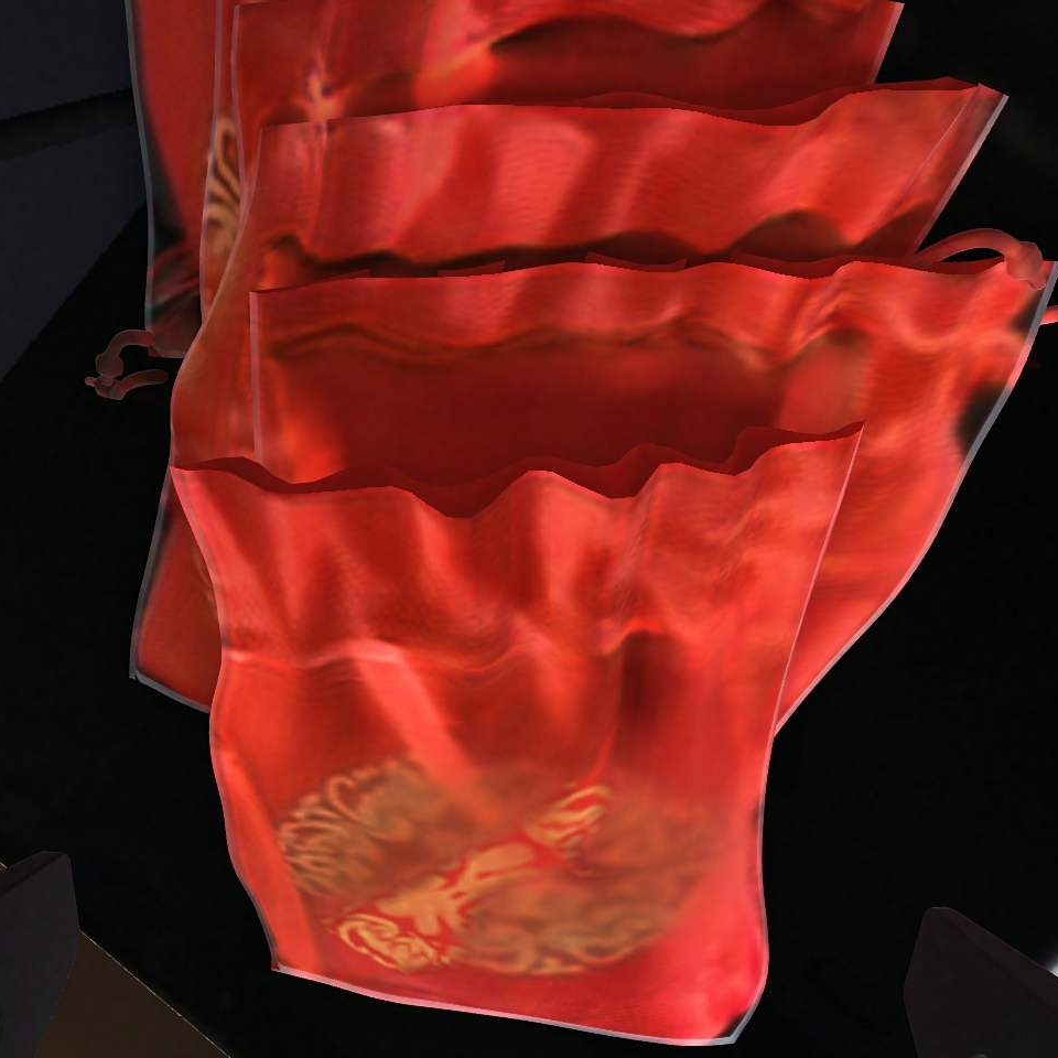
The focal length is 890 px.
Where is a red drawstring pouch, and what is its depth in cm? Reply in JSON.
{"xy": [547, 851], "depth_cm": 15.3}
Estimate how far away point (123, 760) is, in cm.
19.4
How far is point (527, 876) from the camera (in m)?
0.158
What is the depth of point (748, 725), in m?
0.146
